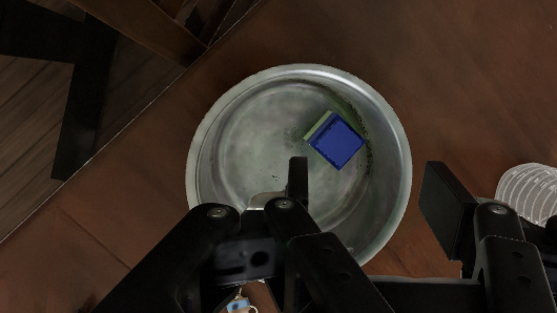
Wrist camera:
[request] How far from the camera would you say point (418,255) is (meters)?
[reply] 0.387 meters
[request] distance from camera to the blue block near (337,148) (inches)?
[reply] 12.4 inches
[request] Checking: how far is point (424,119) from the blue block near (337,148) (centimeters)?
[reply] 10.2 centimeters
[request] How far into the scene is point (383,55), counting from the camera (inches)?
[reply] 13.9 inches
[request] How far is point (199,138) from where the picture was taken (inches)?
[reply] 10.7 inches
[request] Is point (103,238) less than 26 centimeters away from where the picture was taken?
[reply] no
